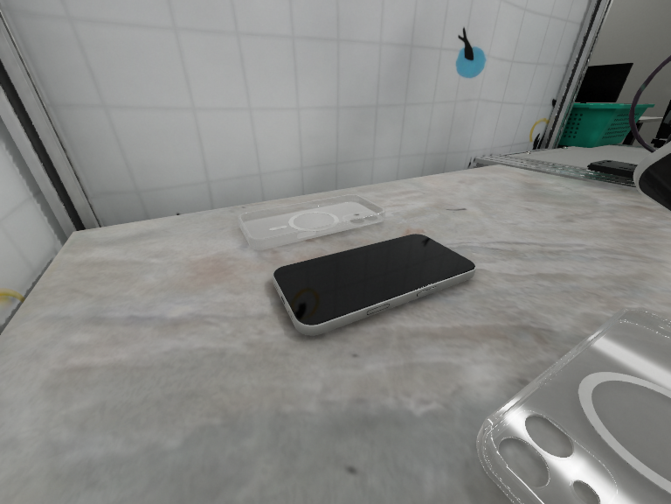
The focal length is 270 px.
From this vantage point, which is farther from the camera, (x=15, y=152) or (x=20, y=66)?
(x=15, y=152)

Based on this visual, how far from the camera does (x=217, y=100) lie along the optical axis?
1.171 feet

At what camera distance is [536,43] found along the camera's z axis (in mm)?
592

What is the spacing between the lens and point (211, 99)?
0.353 meters

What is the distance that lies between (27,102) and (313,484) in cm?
38.9

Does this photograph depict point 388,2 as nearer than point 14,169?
No

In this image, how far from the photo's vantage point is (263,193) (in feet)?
1.442

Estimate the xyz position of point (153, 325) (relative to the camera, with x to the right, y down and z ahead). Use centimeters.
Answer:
(-11.1, 4.5, 16.5)

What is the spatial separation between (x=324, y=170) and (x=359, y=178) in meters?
0.078

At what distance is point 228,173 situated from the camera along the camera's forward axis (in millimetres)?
401

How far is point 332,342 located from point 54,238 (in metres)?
0.352

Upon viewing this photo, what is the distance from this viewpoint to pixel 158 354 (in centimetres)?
14.5

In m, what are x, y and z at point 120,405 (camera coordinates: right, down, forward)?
(-0.097, 0.069, 0.121)

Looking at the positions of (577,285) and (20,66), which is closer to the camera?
(577,285)

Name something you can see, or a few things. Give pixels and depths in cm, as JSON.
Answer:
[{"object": "black phone", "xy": [326, 307], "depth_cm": 16.5}]

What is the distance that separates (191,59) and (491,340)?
42.4 cm

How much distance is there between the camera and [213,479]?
9.8 centimetres

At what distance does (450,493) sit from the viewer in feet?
0.309
